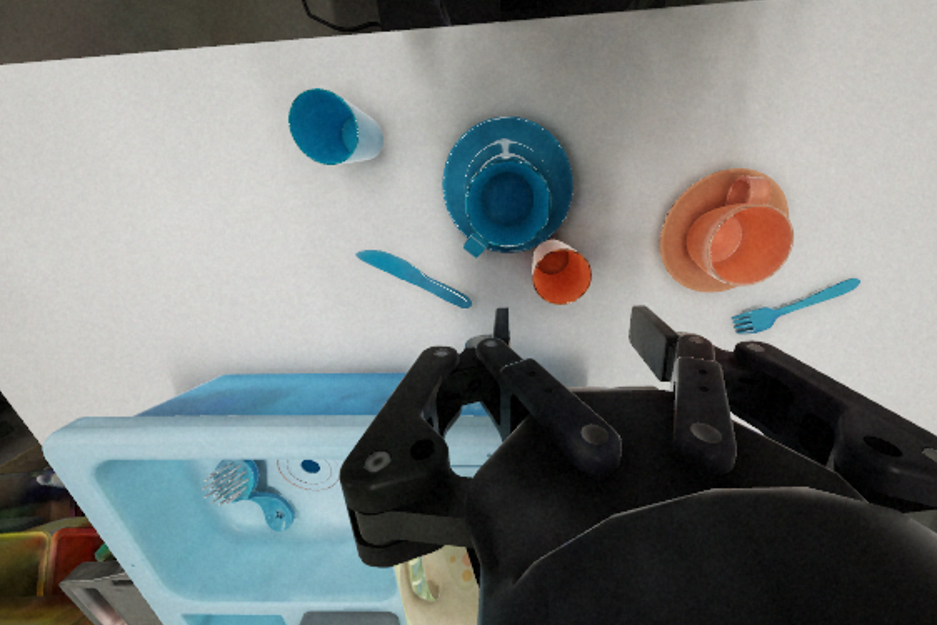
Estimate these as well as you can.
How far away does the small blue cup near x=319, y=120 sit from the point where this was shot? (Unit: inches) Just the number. 8.0
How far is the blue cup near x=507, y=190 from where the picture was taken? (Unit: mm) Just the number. 239
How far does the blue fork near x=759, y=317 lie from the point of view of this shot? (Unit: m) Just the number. 0.273
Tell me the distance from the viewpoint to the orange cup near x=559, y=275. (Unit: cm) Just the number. 26.1
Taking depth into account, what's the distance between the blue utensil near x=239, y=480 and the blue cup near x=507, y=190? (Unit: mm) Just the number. 343
